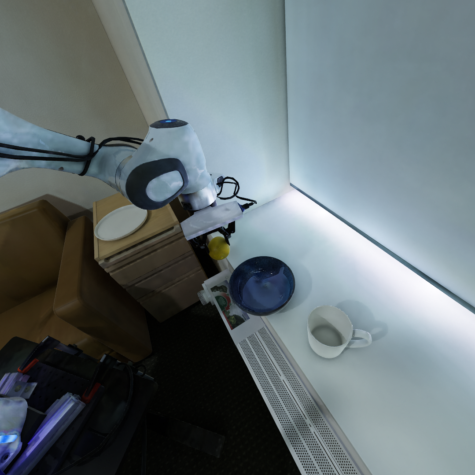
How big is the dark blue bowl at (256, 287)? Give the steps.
Real size ≈ 18.5 cm
Edges: (233, 271), (290, 299)
Apparent size = √((290 - 233)² + (299 - 271)²) = 64 px
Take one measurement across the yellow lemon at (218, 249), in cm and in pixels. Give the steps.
Real size ≈ 6.7 cm
Edges: (212, 239), (224, 258)
Apparent size = √((224 - 212)² + (258 - 239)²) = 22 px
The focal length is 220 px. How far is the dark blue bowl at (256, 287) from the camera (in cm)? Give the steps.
Depth = focal length · real size / apparent size = 220 · 18.5 / 64 = 63.6 cm
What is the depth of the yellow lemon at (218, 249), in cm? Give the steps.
Depth = focal length · real size / apparent size = 220 · 6.7 / 22 = 67.0 cm
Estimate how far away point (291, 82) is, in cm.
68.4
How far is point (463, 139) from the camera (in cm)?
37.9
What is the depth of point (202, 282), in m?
1.38
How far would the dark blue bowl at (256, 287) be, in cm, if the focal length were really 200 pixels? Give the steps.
Depth = focal length · real size / apparent size = 200 · 18.5 / 64 = 57.8 cm
